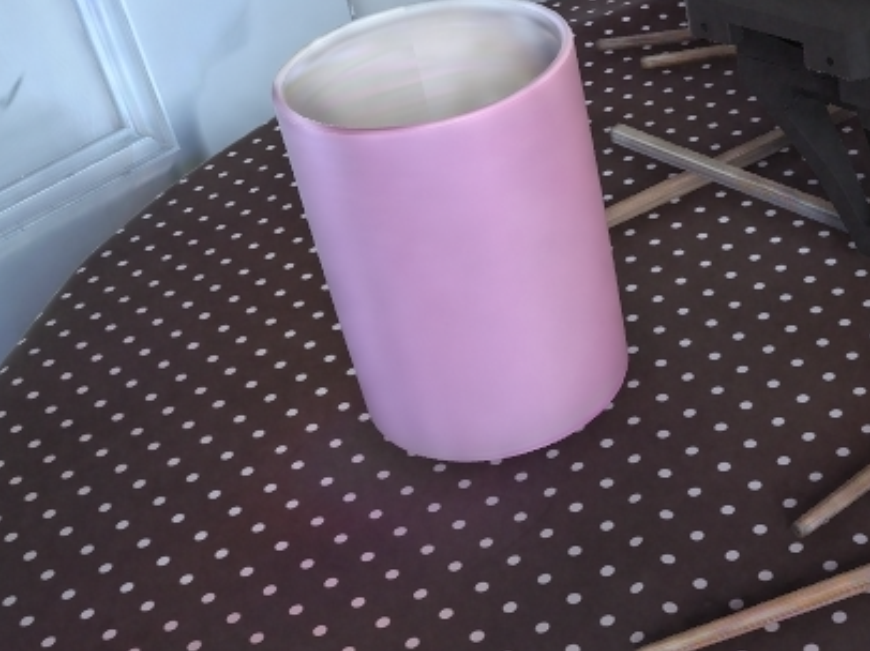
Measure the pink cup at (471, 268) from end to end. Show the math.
Physical size ≈ 13.5 cm
Edge pixels: (406, 4), (518, 453)
Size in the image = sqrt((518 - 406)^2 + (453 - 4)^2) = 463 px
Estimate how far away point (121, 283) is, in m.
0.537
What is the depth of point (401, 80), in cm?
44.0
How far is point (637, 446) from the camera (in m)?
0.422
